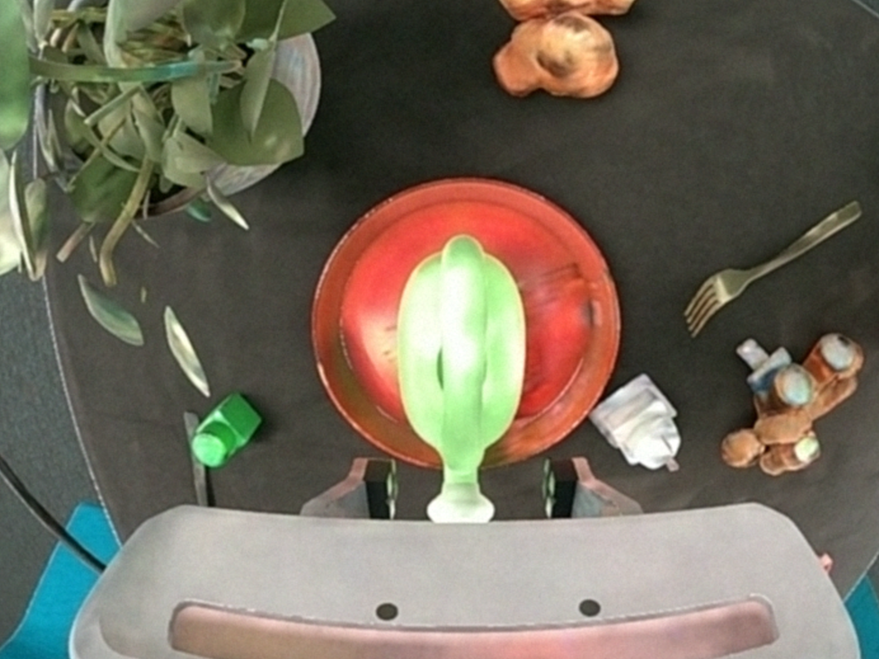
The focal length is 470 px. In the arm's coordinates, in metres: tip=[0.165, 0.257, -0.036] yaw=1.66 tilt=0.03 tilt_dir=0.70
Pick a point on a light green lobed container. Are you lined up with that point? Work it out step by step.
Light green lobed container: pixel (452, 293)
Spot straight below the gripper: (468, 437)
Error right in the picture: about -0.007 m
Error up in the picture: about 0.062 m
Picture right, in the arm's axes = (cos(yaw), sin(yaw)) = (cos(1.66), sin(1.66)) = (-0.089, 0.996)
Picture up, in the arm's axes = (-sin(yaw), cos(yaw)) = (-0.996, -0.089)
Move = error right * picture right + error up * picture up = -0.007 * (-0.089, 0.996) + 0.062 * (-0.996, -0.089) = (-0.061, -0.012) m
Target = tip + move = (0.165, 0.257) + (-0.061, -0.012) = (0.104, 0.245) m
Length of the move = sqrt((-0.061)^2 + (-0.012)^2) = 0.062 m
Lined up (within 0.02 m)? 0.062 >= 0.02, so no
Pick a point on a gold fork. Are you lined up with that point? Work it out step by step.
Gold fork: pixel (729, 288)
Spot straight below the gripper: (468, 437)
Error right in the picture: about 0.196 m
Error up in the picture: about 0.044 m
Picture right, in the arm's axes = (cos(yaw), sin(yaw)) = (cos(1.66), sin(1.66)) = (-0.089, 0.996)
Picture up, in the arm's axes = (-sin(yaw), cos(yaw)) = (-0.996, -0.089)
Move = error right * picture right + error up * picture up = 0.196 * (-0.089, 0.996) + 0.044 * (-0.996, -0.089) = (-0.061, 0.191) m
Target = tip + move = (0.165, 0.257) + (-0.061, 0.191) = (0.104, 0.448) m
Length of the move = sqrt((-0.061)^2 + 0.191^2) = 0.201 m
Lined up (within 0.02 m)? 0.201 >= 0.02, so no
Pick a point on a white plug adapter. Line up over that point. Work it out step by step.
White plug adapter: pixel (644, 426)
Spot straight below the gripper: (468, 437)
Error right in the picture: about 0.128 m
Error up in the picture: about -0.051 m (measured in the arm's xy plane; from this camera angle, the point appears above the landing spot)
Picture right, in the arm's axes = (cos(yaw), sin(yaw)) = (cos(1.66), sin(1.66)) = (-0.089, 0.996)
Picture up, in the arm's axes = (-sin(yaw), cos(yaw)) = (-0.996, -0.089)
Move = error right * picture right + error up * picture up = 0.128 * (-0.089, 0.996) + (-0.051) * (-0.996, -0.089) = (0.039, 0.132) m
Target = tip + move = (0.165, 0.257) + (0.039, 0.132) = (0.204, 0.389) m
Length of the move = sqrt(0.039^2 + 0.132^2) = 0.138 m
Lined up already (within 0.02 m)? 0.138 >= 0.02, so no
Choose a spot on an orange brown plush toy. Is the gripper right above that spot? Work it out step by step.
Orange brown plush toy: pixel (569, 57)
Spot straight below the gripper: (468, 437)
Error right in the picture: about 0.055 m
Error up in the picture: about 0.179 m
Picture right, in the arm's axes = (cos(yaw), sin(yaw)) = (cos(1.66), sin(1.66)) = (-0.089, 0.996)
Picture up, in the arm's axes = (-sin(yaw), cos(yaw)) = (-0.996, -0.089)
Move = error right * picture right + error up * picture up = 0.055 * (-0.089, 0.996) + 0.179 * (-0.996, -0.089) = (-0.183, 0.039) m
Target = tip + move = (0.165, 0.257) + (-0.183, 0.039) = (-0.018, 0.296) m
Length of the move = sqrt((-0.183)^2 + 0.039^2) = 0.187 m
Lined up (within 0.02 m)? 0.187 >= 0.02, so no
